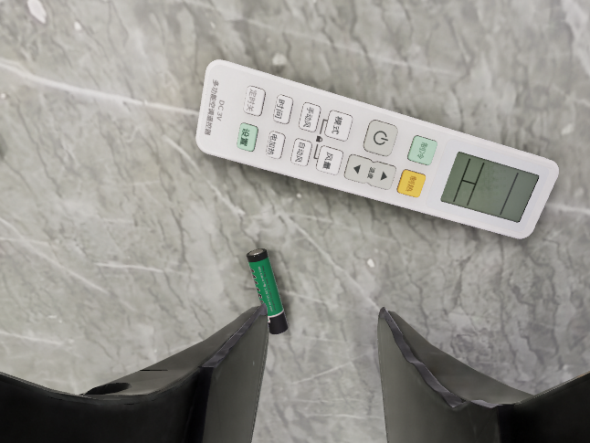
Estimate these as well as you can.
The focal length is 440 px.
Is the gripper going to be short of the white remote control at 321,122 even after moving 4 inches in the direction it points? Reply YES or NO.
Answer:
NO.
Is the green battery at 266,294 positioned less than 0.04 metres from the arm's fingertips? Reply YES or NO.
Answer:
NO.
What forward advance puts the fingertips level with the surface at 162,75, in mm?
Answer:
Depth-wise, along the approach, the surface at 162,75 lies in front of the fingers by 98 millimetres.
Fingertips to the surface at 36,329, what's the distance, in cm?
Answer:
Distance from the claw tips to the surface at 36,329 is estimated at 17.2 centimetres.
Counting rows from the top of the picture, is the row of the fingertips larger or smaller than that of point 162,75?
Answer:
The row number is larger for the fingertips.
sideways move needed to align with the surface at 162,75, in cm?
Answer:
Lining my fingers up with the surface at 162,75 takes a sideways move of 6.9 centimetres to the left.
